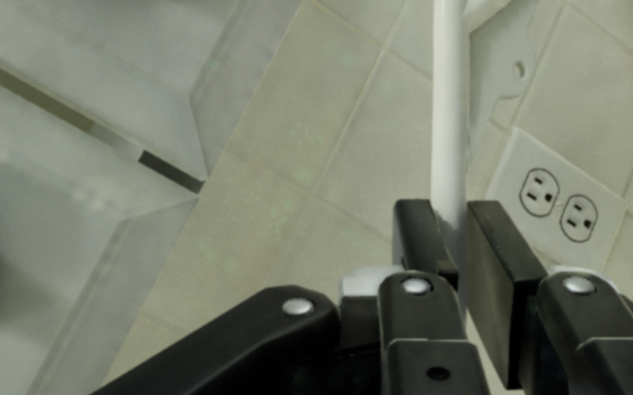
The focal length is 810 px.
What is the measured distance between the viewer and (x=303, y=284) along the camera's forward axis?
506 mm

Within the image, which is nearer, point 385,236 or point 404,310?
point 404,310

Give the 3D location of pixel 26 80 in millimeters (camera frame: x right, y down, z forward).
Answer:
(-61, -25, 172)

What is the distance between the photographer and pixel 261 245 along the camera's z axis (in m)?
0.50

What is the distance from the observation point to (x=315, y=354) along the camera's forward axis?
0.384ft

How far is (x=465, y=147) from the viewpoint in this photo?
0.533 feet

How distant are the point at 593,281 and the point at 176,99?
0.09m

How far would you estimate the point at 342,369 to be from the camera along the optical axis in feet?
0.39

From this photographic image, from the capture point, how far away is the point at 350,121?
52.3 cm

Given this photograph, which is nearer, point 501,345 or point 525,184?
point 501,345

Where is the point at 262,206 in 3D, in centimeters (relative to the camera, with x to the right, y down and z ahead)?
(-3.3, 0.5, 49.8)

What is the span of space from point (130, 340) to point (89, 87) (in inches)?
12.57

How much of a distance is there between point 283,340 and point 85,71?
0.08 metres

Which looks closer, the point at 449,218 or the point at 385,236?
the point at 449,218

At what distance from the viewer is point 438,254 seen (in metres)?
0.14

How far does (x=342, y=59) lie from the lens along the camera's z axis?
522 millimetres

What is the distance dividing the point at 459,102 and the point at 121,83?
7.0 centimetres
